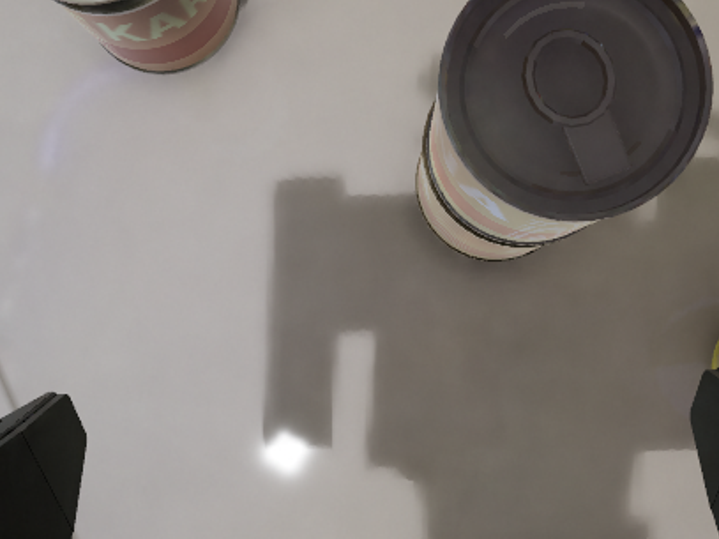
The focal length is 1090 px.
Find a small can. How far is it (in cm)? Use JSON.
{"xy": [440, 223], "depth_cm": 33.3}
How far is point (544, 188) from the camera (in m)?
0.216
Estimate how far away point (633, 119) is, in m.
0.217
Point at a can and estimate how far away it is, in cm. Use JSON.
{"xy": [544, 126], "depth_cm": 21.8}
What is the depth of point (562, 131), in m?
0.217
